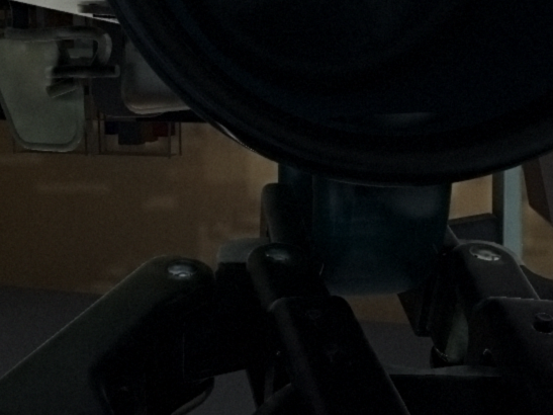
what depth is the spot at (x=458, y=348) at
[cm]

Around 13.2 cm.

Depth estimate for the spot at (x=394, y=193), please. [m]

Close to 0.124 m.

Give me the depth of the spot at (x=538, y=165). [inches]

The camera is 62.6 in from the spot at (x=538, y=165).

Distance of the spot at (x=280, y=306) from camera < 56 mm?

no

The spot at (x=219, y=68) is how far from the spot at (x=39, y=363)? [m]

I get 0.055 m.

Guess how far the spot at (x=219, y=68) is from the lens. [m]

0.112 m from the camera.

